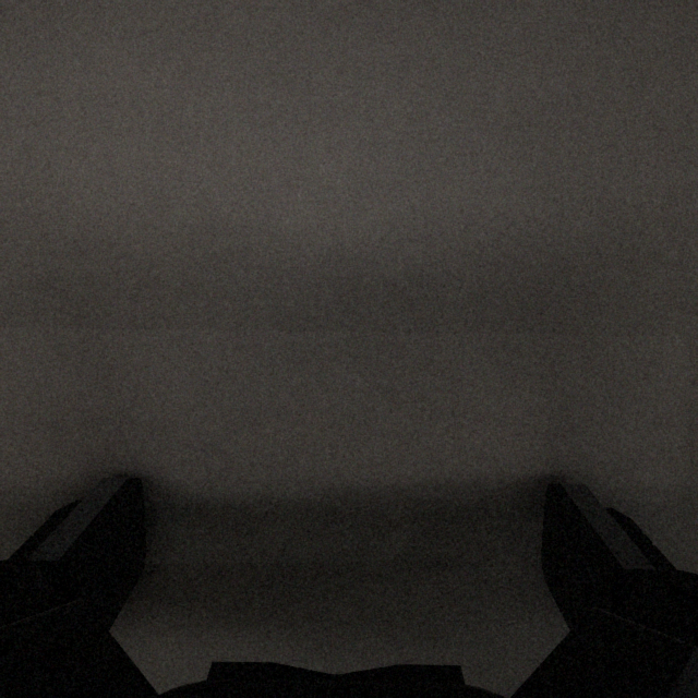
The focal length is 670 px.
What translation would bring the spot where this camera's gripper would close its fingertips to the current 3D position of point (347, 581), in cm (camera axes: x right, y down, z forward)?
(0.1, 1.7, 0.3)

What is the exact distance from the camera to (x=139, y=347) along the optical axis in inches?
5.48

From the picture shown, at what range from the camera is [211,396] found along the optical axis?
14.1cm

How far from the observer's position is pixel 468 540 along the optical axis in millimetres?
151

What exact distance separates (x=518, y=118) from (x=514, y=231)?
2.2 centimetres

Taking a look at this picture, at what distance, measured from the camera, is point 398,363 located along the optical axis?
0.468ft

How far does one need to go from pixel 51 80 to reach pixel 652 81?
11.8 centimetres

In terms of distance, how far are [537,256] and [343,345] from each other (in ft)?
0.15

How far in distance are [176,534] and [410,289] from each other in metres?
0.07

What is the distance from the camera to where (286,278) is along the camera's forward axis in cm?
13.9

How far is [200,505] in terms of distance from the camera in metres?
0.14

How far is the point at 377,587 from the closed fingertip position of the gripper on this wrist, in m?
0.02

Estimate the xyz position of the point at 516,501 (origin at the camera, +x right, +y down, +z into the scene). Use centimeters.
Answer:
(3.7, 3.4, 14.9)

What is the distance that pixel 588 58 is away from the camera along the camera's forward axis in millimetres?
134

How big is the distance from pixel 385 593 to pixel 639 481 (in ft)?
0.20

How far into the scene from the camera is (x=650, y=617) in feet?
0.30

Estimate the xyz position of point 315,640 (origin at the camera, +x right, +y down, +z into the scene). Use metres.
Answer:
(-0.008, 0.067, 0.155)

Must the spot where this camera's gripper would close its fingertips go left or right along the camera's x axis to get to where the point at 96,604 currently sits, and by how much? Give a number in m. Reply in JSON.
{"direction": "left", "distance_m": 0.043}

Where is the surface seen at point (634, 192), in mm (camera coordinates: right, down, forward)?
(59, -32, 139)

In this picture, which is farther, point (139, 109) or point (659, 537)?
point (659, 537)

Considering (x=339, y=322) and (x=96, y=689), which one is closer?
(x=96, y=689)

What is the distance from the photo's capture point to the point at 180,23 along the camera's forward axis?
128mm

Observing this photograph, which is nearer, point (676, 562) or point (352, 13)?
point (352, 13)

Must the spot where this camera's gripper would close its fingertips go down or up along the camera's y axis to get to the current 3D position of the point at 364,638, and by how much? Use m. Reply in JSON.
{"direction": "down", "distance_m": 0.031}

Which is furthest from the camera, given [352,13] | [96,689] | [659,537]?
[659,537]

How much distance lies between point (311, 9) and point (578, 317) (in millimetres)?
82

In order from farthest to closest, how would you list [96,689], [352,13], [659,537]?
[659,537] → [352,13] → [96,689]
